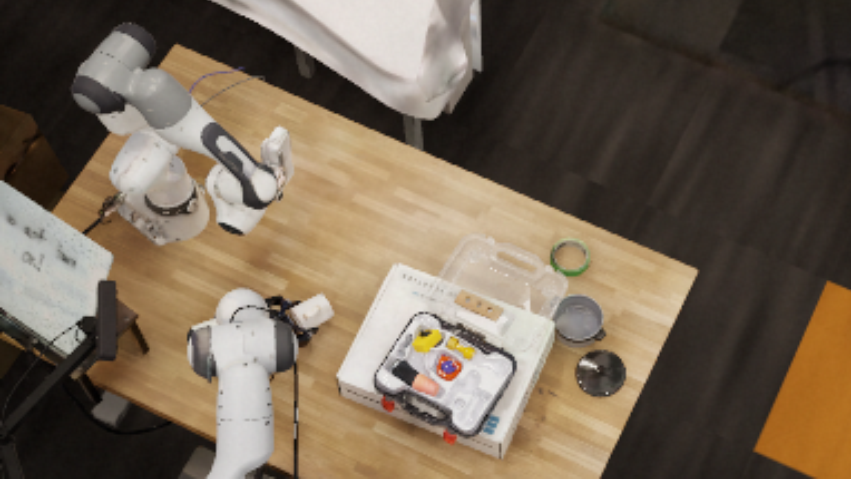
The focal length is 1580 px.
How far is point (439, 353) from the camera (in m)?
3.694
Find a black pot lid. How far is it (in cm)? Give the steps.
Position in the image: (593, 373)
Edge pixels: (574, 374), (625, 374)
Span in the image = 625 - 574 = 51 px
Physical span ~ 12.4 cm
Distance = focal length * physical span / span in the image = 1580 * 12.4 / 51 = 384.2 cm
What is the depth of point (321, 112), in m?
4.192
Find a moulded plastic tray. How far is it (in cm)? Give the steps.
Position in the image: (477, 379)
Edge pixels: (394, 346), (494, 402)
Span in the image = sqrt((494 - 394)**2 + (402 - 346)**2) = 115 px
Physical span ~ 26.9 cm
Distance = focal length * physical span / span in the image = 1580 * 26.9 / 115 = 369.6 cm
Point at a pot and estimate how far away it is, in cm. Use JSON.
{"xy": [571, 313], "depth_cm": 391.3}
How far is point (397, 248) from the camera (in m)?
3.995
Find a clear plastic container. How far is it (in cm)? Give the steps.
Position in the image: (517, 284)
Edge pixels: (417, 418), (523, 249)
Span in the image = sqrt((523 - 417)**2 + (418 - 249)**2) = 199 px
Physical span ~ 50.0 cm
Distance = focal length * physical span / span in the image = 1580 * 50.0 / 199 = 397.0 cm
